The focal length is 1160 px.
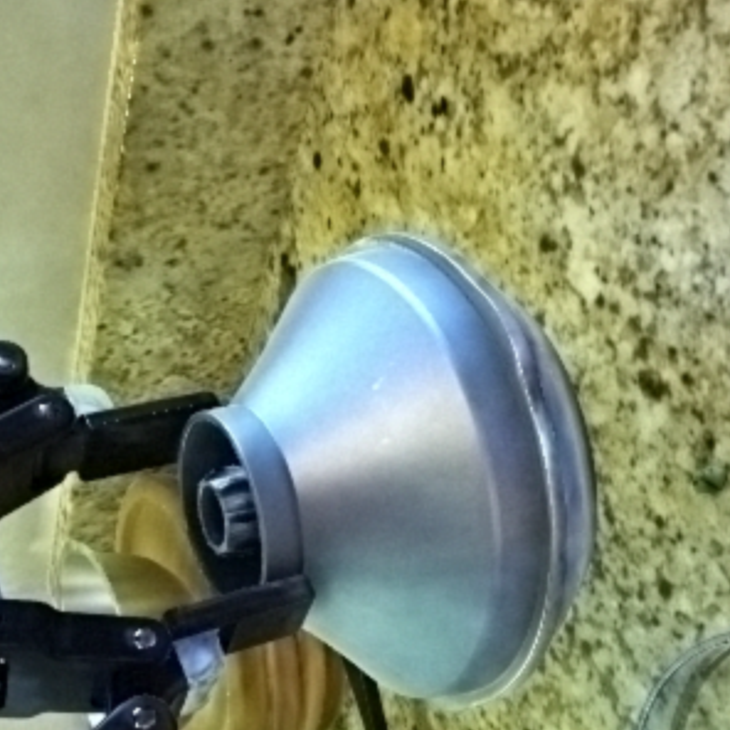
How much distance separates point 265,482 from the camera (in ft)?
0.939

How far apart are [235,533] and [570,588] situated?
0.087 m

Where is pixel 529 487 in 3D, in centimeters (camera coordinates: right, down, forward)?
(4.0, 2.9, 27.7)

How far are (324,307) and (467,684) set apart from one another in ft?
0.352

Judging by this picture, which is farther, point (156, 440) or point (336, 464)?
point (156, 440)

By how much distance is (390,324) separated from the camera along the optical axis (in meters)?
0.293

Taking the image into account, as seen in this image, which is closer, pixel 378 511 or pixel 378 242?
pixel 378 511

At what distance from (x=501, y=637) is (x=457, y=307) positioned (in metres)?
0.084

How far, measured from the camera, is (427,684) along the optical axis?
30.9 cm

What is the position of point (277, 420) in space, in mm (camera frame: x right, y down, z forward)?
(-22, 14, 296)

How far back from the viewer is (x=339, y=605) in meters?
0.297

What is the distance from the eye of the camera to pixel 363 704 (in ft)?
2.015

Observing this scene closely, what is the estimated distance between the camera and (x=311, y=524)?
0.288 metres

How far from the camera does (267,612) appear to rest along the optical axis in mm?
283

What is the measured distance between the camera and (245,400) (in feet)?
1.014

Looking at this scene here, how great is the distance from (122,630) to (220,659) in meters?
0.024

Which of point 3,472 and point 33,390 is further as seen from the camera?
point 33,390

